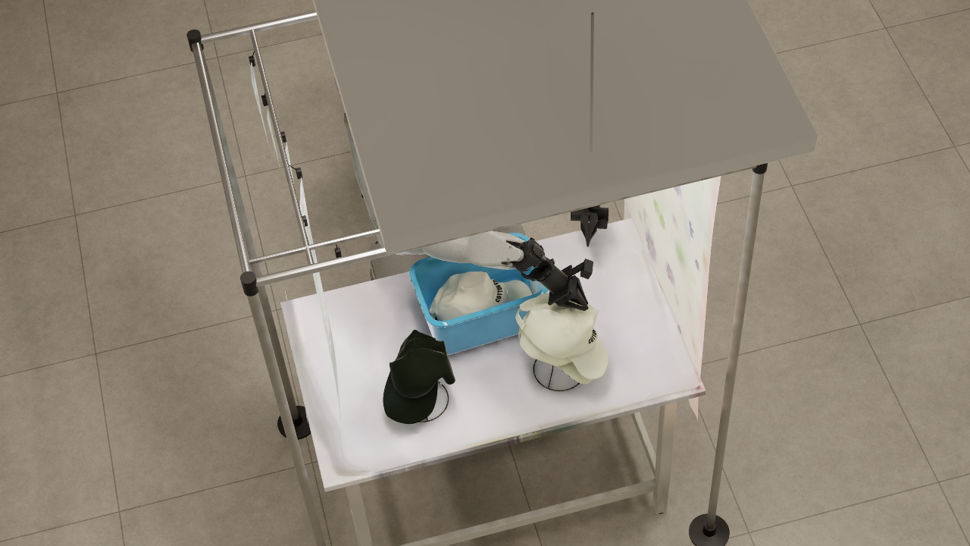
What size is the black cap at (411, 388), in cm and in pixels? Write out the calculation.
Physical size ≈ 24.5 cm
Endpoints: (391, 419), (443, 340)
Apparent size = √((443 − 391)² + (419 − 340)²) = 95 px
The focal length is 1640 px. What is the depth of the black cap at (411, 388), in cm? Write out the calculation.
Depth = focal length × physical size / apparent size = 1640 × 24.5 / 95 = 422.9 cm
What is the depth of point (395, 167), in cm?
222.9
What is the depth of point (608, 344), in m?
4.370
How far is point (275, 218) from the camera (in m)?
5.628
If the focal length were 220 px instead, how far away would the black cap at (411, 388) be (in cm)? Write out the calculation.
Depth = focal length × physical size / apparent size = 220 × 24.5 / 95 = 56.7 cm
